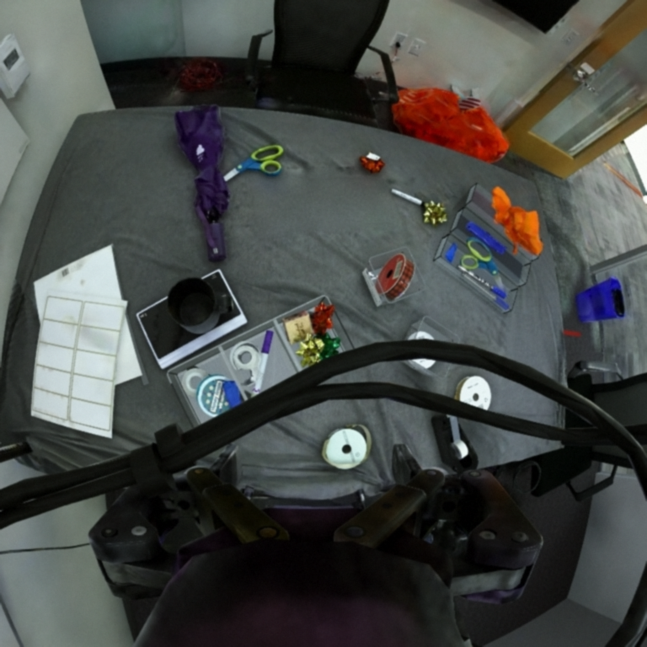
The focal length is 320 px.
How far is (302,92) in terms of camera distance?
108.6cm

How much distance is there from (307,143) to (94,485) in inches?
33.10

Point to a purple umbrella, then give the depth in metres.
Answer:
(197,121), 0.593 metres

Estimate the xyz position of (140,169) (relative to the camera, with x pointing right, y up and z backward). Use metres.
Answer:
(-0.437, 0.366, -0.627)

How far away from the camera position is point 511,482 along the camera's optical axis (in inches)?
58.96

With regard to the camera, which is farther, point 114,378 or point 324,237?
point 324,237

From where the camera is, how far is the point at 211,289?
0.502 metres

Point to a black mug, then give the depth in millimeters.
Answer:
[199, 312], 561 millimeters

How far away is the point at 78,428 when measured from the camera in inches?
19.81

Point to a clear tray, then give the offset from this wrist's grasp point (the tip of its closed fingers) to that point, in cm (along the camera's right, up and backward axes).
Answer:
[510, 266], offset (50.4, 23.0, -58.1)

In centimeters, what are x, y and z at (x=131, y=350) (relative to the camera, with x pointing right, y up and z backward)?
(-37.8, -5.2, -56.2)

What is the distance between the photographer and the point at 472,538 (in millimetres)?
75

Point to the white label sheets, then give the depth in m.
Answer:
(82,394), 0.518 m

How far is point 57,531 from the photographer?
0.598 metres

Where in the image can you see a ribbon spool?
(358, 454)

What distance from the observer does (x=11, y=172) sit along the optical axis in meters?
0.419

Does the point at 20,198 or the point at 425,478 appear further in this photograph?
the point at 20,198

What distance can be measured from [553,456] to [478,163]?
1195 mm

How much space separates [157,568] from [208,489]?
0.120 ft

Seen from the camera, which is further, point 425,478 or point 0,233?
point 0,233

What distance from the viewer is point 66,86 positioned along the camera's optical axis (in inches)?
19.63

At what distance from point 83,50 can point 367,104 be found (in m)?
1.084
